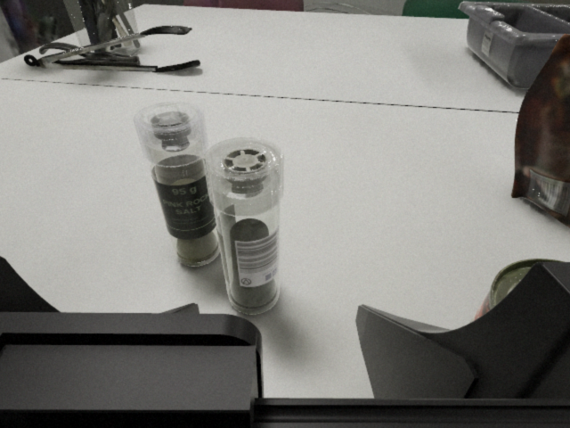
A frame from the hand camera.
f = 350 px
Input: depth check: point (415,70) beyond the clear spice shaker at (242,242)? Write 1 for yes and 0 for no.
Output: 1
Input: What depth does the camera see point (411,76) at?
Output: Looks like 70.1 cm.
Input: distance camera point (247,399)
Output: It's 3.6 cm away.
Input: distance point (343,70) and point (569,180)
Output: Best guess: 49.0 cm.
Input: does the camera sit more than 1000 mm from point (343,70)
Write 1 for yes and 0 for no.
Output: 0
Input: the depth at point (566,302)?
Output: 4.8 cm from the camera.
